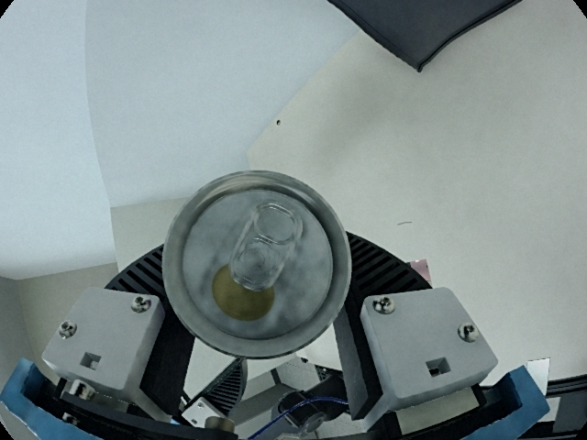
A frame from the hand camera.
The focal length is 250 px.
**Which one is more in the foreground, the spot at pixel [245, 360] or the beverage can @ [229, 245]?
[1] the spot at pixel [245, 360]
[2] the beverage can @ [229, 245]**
[2]

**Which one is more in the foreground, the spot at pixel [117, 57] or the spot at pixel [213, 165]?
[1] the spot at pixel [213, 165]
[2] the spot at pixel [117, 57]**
[2]

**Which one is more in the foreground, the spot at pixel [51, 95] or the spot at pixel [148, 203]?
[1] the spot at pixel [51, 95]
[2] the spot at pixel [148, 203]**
[1]

